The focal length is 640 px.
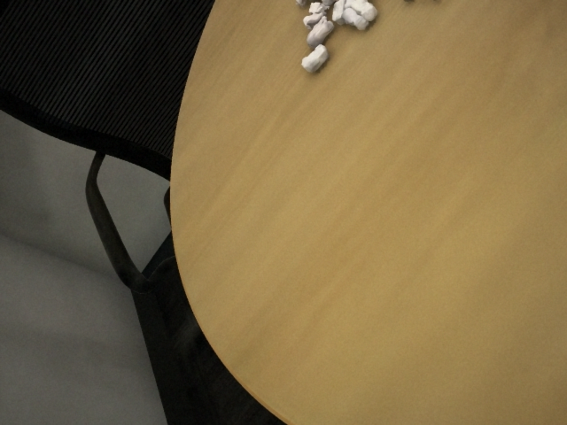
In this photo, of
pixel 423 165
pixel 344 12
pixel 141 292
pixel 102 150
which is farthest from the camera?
pixel 102 150

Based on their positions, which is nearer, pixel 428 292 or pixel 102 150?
pixel 428 292

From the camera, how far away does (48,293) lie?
1810 mm

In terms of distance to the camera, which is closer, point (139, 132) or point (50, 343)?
point (139, 132)

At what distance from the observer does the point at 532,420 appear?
1.002 ft

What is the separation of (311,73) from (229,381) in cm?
126.6

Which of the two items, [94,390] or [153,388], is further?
[153,388]

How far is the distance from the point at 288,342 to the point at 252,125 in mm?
254

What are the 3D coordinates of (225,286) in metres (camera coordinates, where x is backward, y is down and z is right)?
(-0.553, 0.064, -0.050)

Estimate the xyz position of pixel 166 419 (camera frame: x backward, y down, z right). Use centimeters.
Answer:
(-166.8, 54.1, -30.7)

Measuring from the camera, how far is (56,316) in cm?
174.2

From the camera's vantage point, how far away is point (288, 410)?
432 millimetres

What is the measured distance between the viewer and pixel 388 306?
403 mm

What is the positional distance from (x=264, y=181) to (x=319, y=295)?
0.154 m

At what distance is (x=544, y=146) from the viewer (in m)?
0.365

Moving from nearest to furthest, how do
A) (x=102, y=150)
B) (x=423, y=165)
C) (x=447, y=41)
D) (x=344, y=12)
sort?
(x=423, y=165) < (x=447, y=41) < (x=344, y=12) < (x=102, y=150)

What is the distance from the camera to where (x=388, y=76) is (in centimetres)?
50.2

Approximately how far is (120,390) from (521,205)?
147.7cm

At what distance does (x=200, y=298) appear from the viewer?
1.887 feet

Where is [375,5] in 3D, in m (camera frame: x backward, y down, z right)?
(-0.559, -0.181, 0.080)

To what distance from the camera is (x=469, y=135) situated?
41.2cm

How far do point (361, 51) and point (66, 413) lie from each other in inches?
48.13

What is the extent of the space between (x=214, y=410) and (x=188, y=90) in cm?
113.2
